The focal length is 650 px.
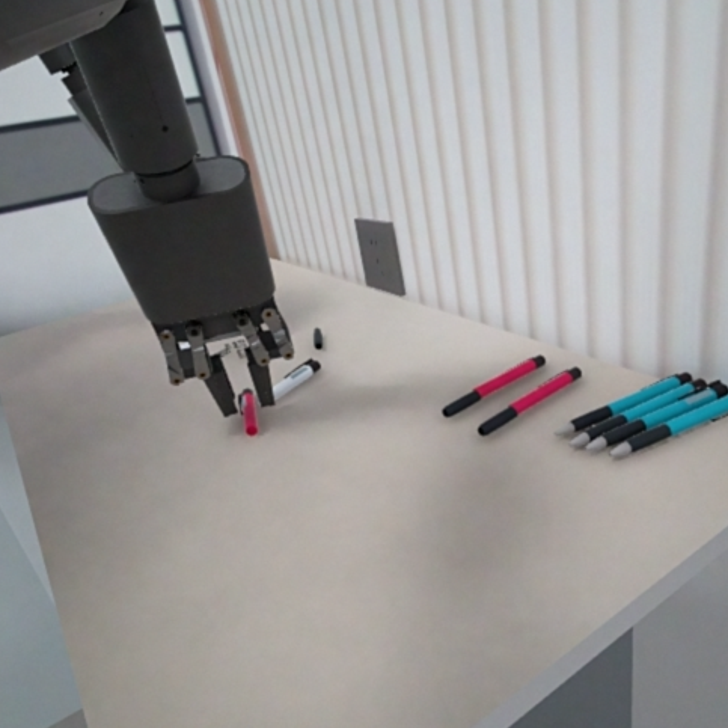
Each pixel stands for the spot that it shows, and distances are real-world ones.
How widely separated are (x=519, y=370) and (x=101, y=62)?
14.58 inches

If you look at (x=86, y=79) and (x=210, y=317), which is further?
(x=210, y=317)

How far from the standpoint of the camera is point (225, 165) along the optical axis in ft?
1.428

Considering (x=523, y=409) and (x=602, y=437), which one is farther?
(x=523, y=409)

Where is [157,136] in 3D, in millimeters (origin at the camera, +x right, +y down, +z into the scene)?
(-110, -122, 380)

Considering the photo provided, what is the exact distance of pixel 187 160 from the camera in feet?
1.311

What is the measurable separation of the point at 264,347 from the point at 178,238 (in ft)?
0.416

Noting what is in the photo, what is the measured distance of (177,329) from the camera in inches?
19.37

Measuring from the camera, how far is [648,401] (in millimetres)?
465

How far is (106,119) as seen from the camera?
377 mm

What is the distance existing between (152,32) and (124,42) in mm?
17

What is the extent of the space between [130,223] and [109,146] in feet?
0.806

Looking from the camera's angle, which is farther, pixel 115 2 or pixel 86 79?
pixel 86 79

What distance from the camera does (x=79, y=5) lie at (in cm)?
21.2

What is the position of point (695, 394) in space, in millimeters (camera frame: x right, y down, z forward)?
(255, 24, 476)

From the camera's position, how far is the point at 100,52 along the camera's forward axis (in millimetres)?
346

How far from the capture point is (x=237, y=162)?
437mm
